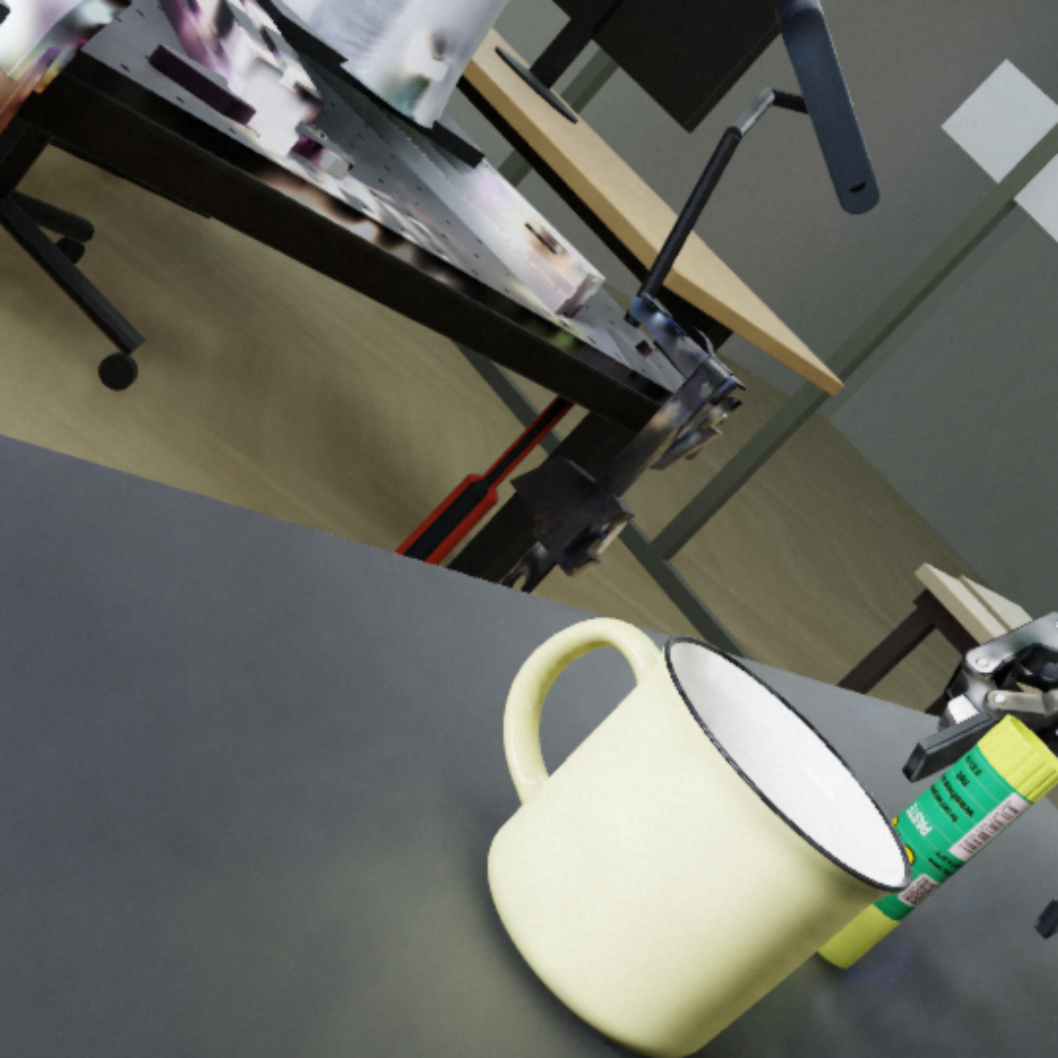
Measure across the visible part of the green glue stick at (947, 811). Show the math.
Real size ≈ 2.9 cm
Edge pixels: (927, 788), (982, 849)
Size in the image = √((982 − 927)² + (849 − 788)²) = 82 px
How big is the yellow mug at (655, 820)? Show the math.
Real size ≈ 12.4 cm
Edge pixels: (529, 657), (780, 983)
Size in the image = √((780 − 529)² + (983 − 657)²) = 411 px
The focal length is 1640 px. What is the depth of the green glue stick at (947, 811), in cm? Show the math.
Distance = focal length × real size ÷ size in the image = 1640 × 2.9 ÷ 82 = 58.0 cm
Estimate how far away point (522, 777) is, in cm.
50.0
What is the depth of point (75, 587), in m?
0.436
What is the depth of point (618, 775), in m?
0.445
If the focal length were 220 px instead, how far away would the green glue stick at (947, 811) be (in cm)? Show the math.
Distance = focal length × real size ÷ size in the image = 220 × 2.9 ÷ 82 = 7.8 cm
